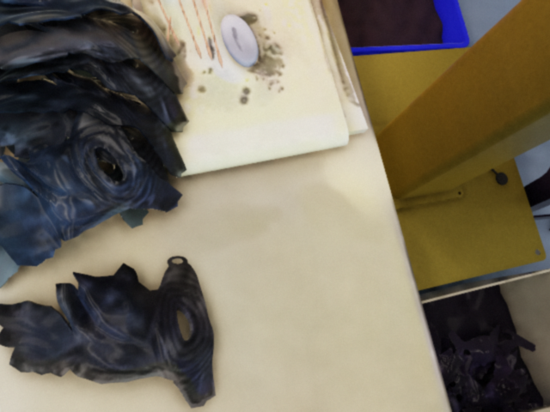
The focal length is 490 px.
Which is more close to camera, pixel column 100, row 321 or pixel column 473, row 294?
Pixel column 100, row 321.

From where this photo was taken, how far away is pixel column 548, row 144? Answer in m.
Approx. 1.441 m.

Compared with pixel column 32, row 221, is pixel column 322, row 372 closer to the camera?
No.

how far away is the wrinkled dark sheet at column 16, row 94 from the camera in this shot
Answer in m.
Approx. 0.355 m.

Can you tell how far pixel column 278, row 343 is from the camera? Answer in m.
Approx. 0.391 m.

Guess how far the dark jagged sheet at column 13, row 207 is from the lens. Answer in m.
Approx. 0.337 m.

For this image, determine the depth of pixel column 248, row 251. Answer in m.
Approx. 0.404 m.

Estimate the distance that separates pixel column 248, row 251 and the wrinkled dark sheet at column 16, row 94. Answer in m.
Approx. 0.206 m.

